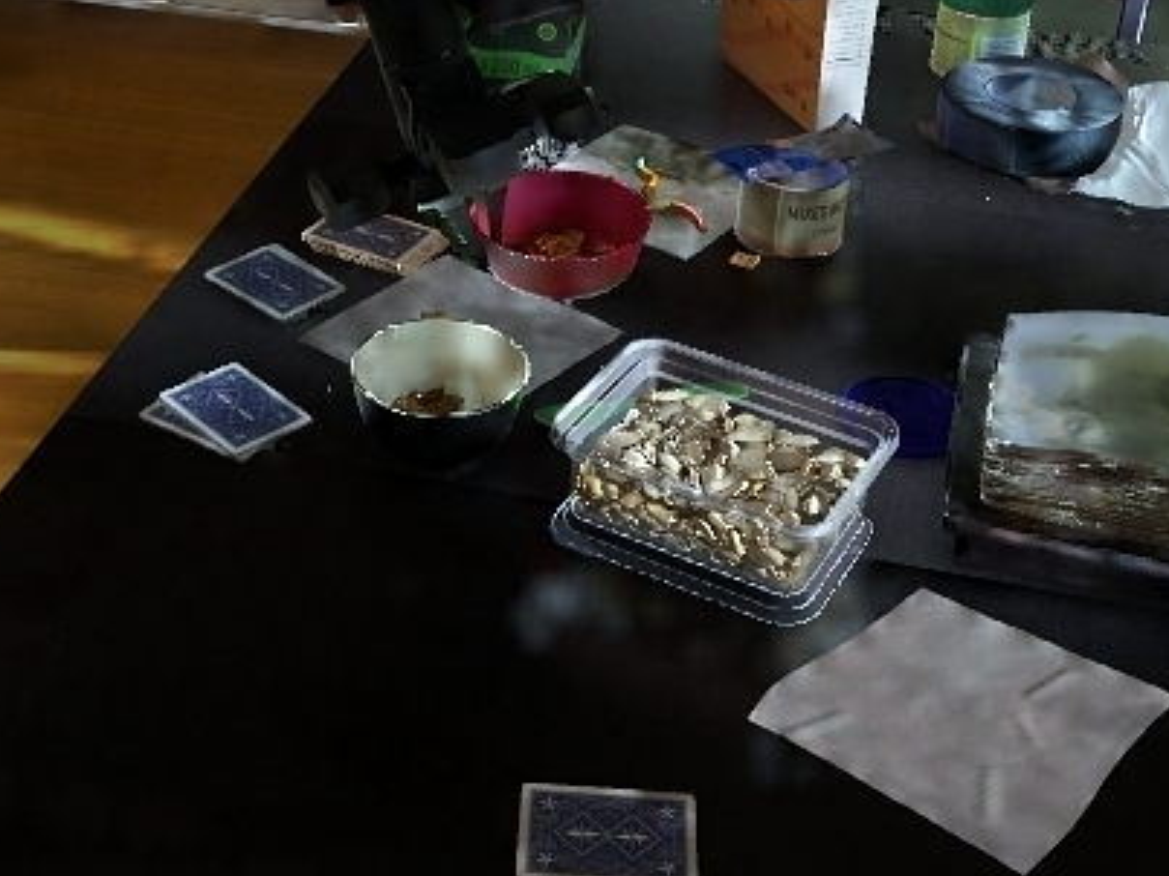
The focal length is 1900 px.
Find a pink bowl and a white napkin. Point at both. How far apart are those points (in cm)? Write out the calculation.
Pink bowl: pixel (569, 204), depth: about 131.7 cm
White napkin: pixel (1028, 703), depth: about 103.9 cm
Gap across the image: about 36.4 cm
Depth gap = 131.7 - 103.9 = 27.8 cm
Straight-line distance = sqrt(gap across the image^2 + depth gap^2) = sqrt(36.4^2 + 27.8^2) = 45.8 cm
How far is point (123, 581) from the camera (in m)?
1.107
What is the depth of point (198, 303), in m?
1.382
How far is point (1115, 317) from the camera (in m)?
1.232
